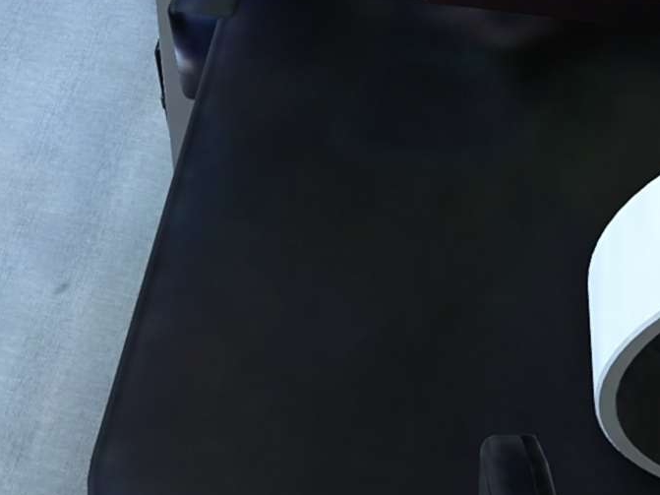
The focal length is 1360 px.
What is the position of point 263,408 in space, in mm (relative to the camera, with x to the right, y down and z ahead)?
(-13, 31, 262)

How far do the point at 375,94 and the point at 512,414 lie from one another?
0.280 ft

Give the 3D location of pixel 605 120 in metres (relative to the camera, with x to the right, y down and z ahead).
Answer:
(0.061, -0.028, 0.301)

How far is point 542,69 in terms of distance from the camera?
0.31 metres

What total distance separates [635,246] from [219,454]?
9.3 cm

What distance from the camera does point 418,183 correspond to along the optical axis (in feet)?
0.96

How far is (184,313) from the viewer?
275mm

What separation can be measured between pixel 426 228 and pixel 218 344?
0.05 m

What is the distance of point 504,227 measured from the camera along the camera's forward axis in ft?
0.94

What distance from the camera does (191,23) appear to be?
324 millimetres

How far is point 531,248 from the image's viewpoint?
28.2cm

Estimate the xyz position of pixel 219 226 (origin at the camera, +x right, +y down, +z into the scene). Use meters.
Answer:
(-0.023, -0.004, 0.287)

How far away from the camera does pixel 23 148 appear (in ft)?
2.40

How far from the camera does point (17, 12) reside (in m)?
0.78

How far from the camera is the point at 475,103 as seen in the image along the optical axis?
305mm

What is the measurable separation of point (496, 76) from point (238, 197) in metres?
0.07
